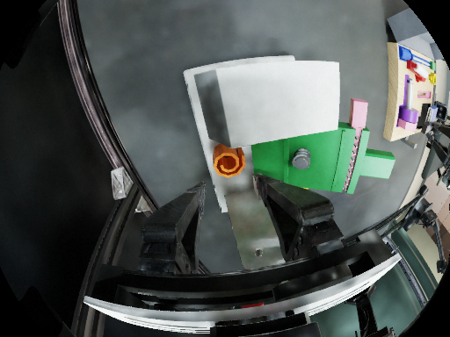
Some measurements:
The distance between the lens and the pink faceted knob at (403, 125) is 17 cm.
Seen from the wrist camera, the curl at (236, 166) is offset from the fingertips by 1 cm to the right.
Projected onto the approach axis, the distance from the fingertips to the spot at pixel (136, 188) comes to 4 cm.
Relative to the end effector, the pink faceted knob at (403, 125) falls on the right.
